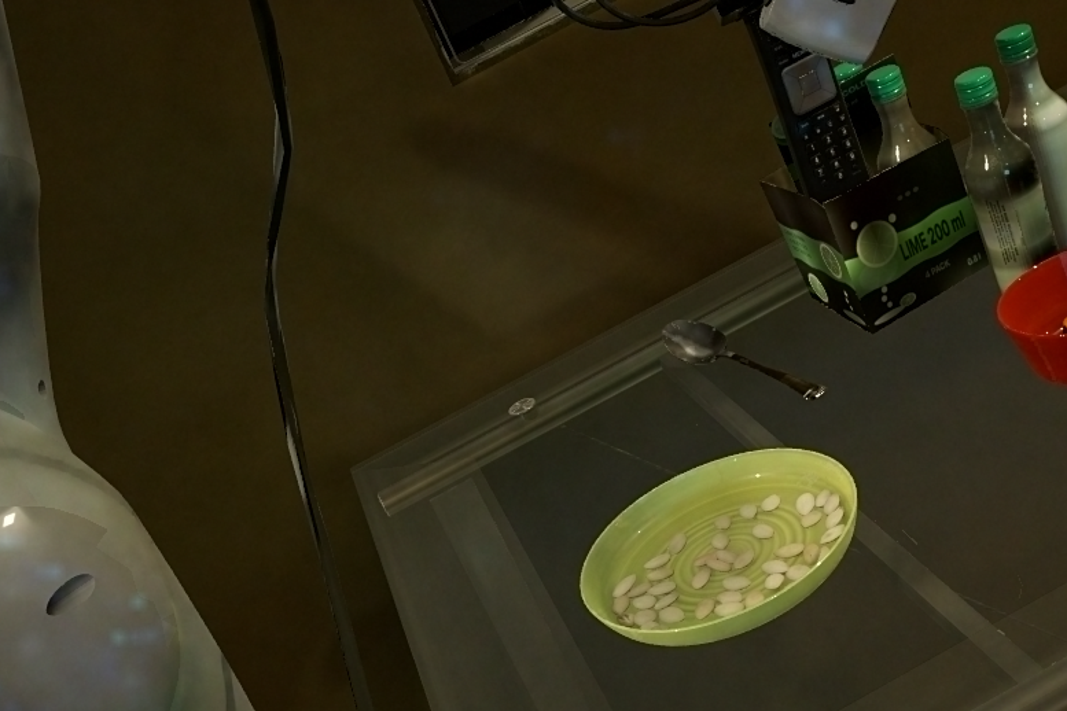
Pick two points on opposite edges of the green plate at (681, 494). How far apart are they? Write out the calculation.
Actual size ≈ 18.3 cm
Edge pixels: (593, 613), (853, 483)
Size in the image = √((853 - 593)² + (613 - 483)²) = 291 px
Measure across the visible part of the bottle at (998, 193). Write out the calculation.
Actual size ≈ 4.7 cm
Edge pixels: (972, 202), (1040, 180)
Size in the image = √((1040 - 972)² + (202 - 180)²) = 71 px
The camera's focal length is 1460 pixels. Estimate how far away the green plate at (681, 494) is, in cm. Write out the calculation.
Depth = focal length × actual size / size in the image = 1460 × 18.3 / 291 = 91.8 cm
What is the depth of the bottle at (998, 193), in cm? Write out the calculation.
Depth = focal length × actual size / size in the image = 1460 × 4.7 / 71 = 96.6 cm
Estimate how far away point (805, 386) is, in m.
1.072
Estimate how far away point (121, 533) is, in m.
0.390
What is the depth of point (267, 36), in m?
0.373
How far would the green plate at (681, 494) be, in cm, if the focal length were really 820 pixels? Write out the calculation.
Depth = focal length × actual size / size in the image = 820 × 18.3 / 291 = 51.6 cm
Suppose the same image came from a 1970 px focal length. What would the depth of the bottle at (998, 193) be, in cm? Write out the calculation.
Depth = focal length × actual size / size in the image = 1970 × 4.7 / 71 = 130.4 cm
